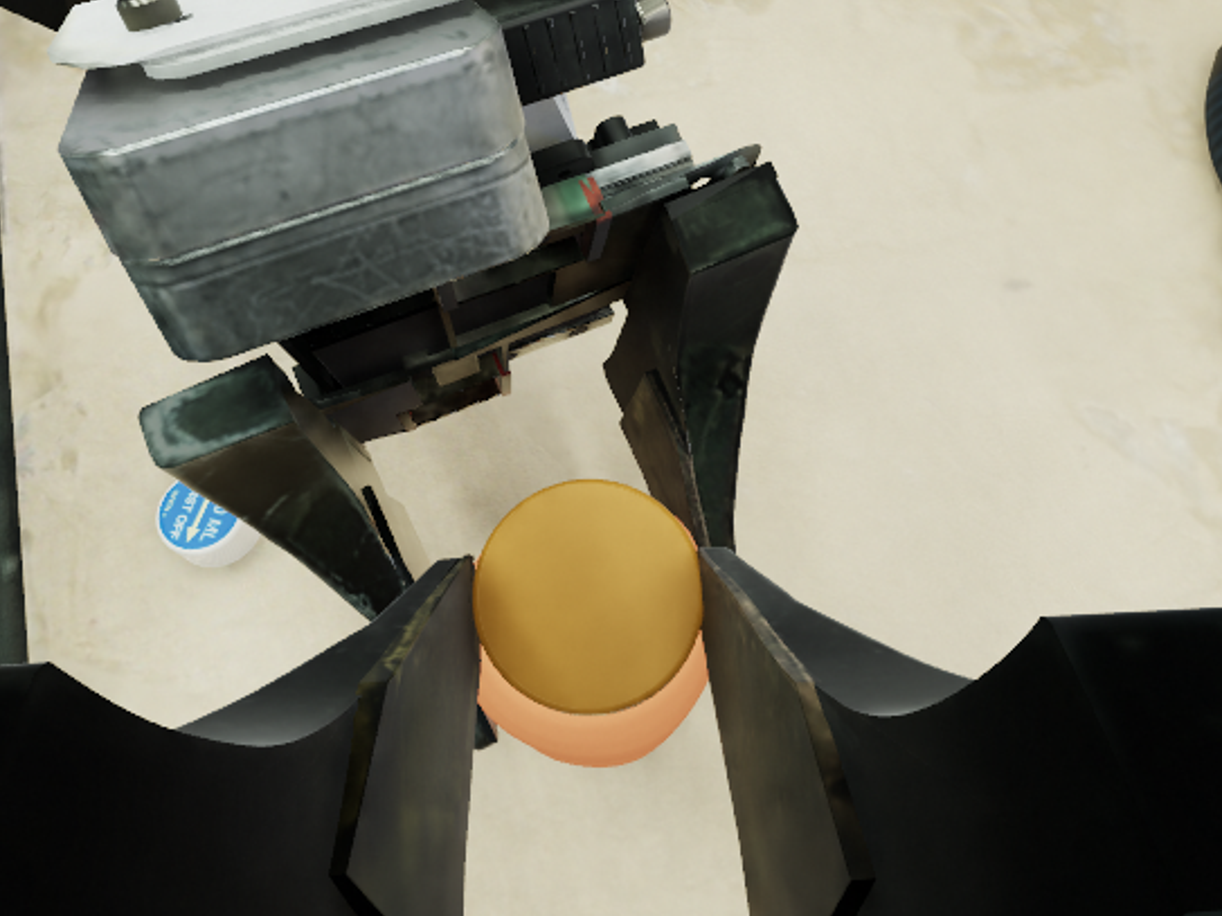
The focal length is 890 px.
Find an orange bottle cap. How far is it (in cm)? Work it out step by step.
Pixel: (597, 602)
Endpoints: (588, 479), (588, 715)
Apparent size = 715 - 479 = 236 px
Actual size ≈ 3.9 cm
Depth = focal length × actual size / apparent size = 890 × 3.9 / 236 = 14.7 cm
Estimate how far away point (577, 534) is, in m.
0.15
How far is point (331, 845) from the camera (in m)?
0.08
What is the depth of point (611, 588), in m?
0.15
